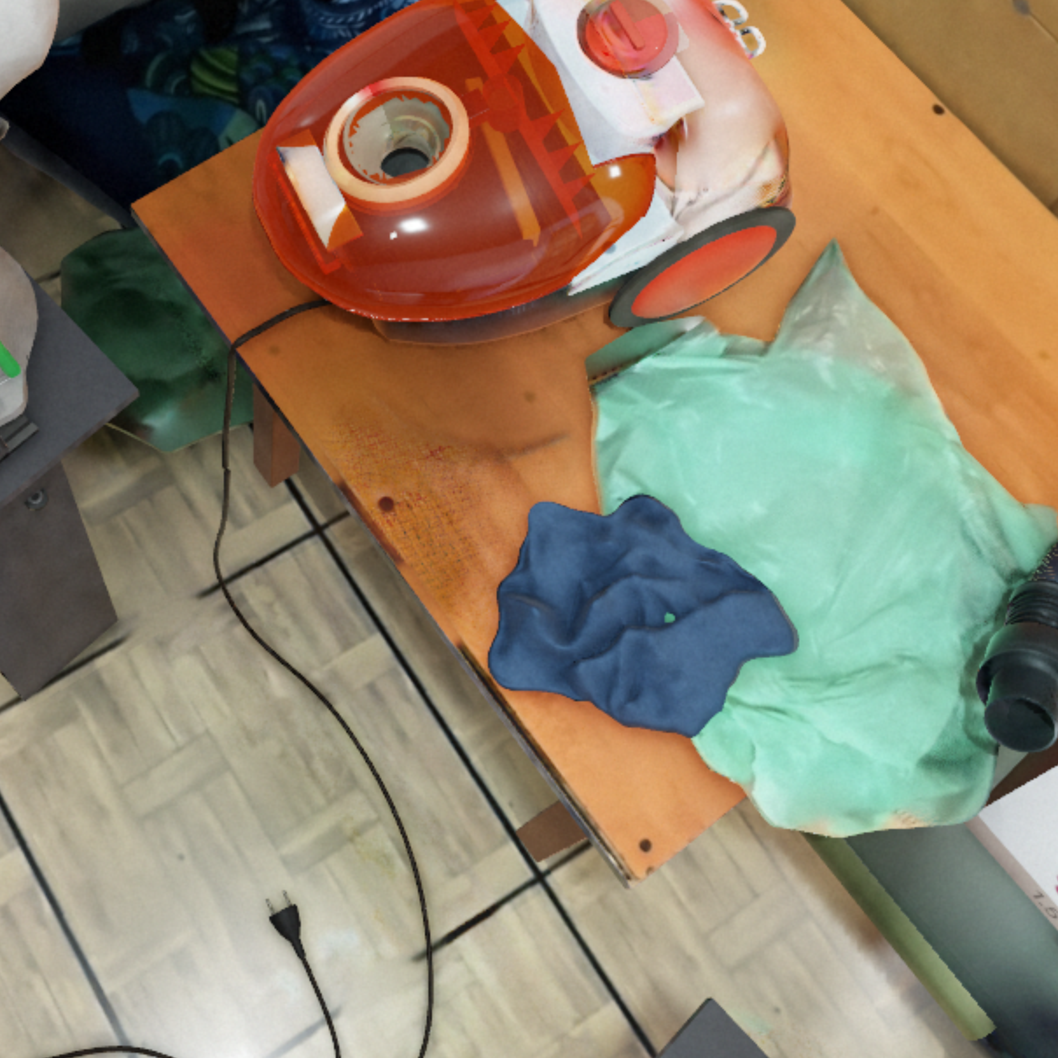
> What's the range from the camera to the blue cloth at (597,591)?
approx. 99.2 centimeters
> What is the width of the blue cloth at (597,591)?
approx. 18.0 centimeters
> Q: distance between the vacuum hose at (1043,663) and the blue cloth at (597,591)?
approx. 26.7 centimeters
